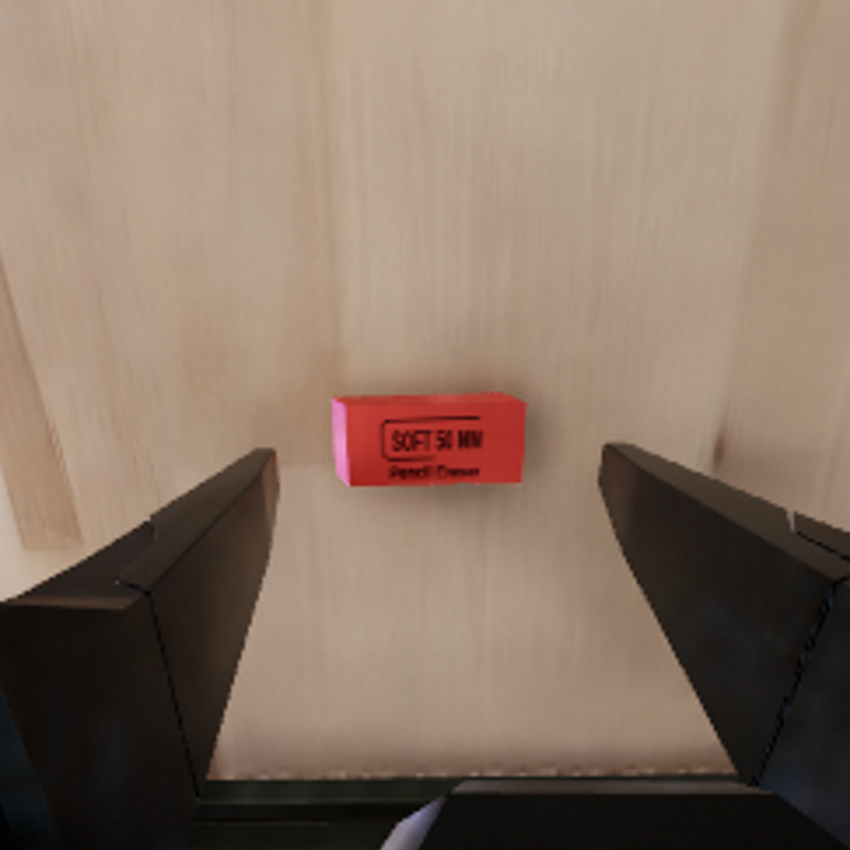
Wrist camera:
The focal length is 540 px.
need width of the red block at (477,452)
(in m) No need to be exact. 0.02 m
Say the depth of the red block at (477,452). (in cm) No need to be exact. 12 cm
